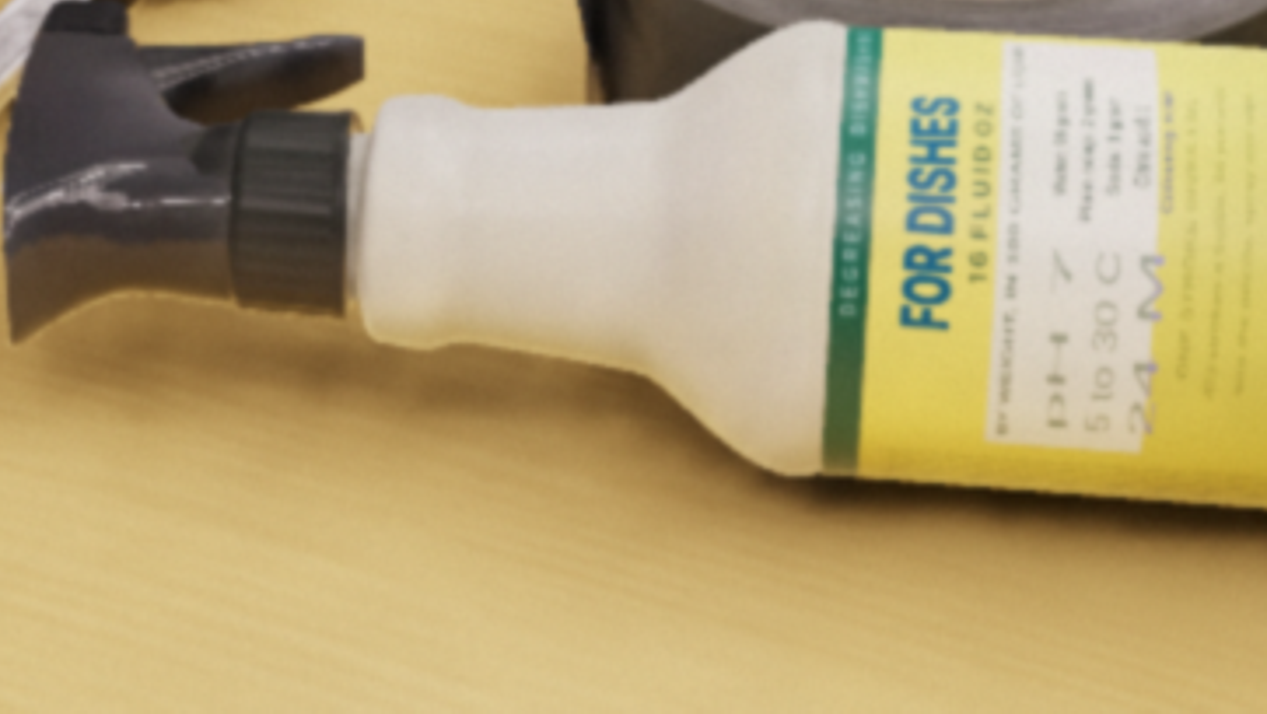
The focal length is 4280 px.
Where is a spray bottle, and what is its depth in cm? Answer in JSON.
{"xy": [936, 267], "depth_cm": 61.7}
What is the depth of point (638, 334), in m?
0.644
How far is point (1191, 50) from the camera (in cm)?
63.6
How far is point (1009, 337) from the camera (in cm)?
61.6
